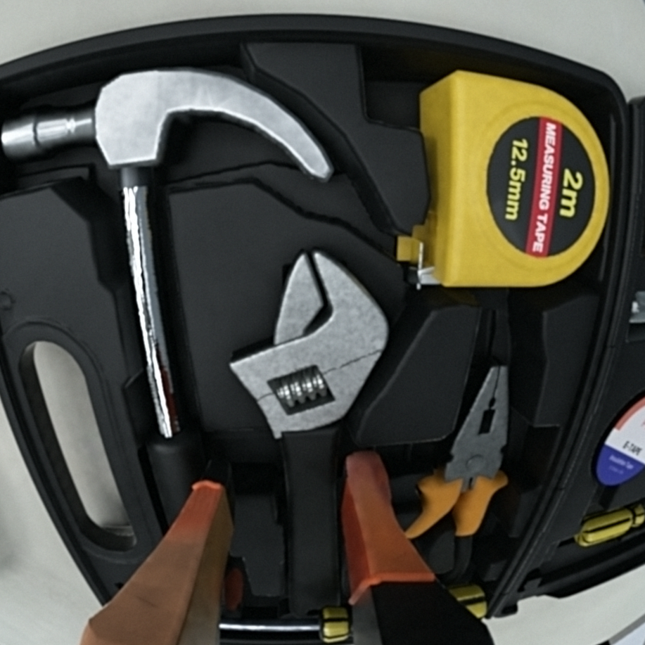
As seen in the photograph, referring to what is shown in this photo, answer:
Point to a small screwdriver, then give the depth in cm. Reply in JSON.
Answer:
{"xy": [634, 516], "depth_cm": 17.3}

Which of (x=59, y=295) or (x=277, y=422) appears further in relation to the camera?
(x=277, y=422)

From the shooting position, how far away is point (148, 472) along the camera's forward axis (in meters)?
0.124

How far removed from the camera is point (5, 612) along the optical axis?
201mm

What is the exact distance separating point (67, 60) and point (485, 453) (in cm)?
18.4

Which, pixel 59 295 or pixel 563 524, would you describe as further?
pixel 563 524

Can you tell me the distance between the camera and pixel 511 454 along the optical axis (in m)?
0.152

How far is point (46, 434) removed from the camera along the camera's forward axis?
115 mm

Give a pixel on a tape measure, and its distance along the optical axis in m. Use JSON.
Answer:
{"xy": [538, 218], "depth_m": 0.092}

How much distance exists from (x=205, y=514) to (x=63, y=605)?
0.234 meters

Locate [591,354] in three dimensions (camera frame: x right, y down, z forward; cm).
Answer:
(9.2, 1.1, 11.5)

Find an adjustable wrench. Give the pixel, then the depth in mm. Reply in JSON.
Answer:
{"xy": [325, 362], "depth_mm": 114}

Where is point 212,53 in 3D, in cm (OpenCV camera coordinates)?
(-2.8, -7.1, 8.6)

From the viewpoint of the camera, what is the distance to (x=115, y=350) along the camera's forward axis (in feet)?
0.336

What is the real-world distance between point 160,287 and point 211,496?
0.200 feet

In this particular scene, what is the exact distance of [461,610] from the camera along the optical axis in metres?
0.066

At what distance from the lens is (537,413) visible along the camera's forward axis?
4.86 inches

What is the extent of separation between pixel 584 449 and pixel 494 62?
138 millimetres

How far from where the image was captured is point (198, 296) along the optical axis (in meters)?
0.114

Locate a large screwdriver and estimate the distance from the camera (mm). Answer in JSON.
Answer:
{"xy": [340, 617], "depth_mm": 147}

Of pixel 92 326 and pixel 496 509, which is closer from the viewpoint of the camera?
pixel 92 326
